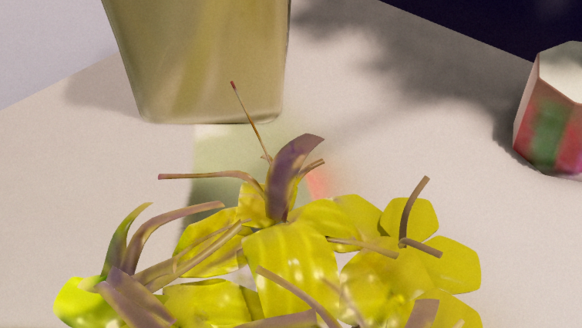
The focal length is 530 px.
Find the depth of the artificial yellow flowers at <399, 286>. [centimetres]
Around 10.5 centimetres.
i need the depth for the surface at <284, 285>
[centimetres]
It's roughly 7.7 centimetres from the lens.
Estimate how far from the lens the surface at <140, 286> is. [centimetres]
8.2 centimetres, roughly.
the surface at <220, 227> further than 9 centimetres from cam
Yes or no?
Yes
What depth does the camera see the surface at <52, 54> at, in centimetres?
About 37.5 centimetres from the camera.
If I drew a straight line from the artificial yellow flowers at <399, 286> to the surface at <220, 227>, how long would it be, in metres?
Best guess: 0.041 metres.
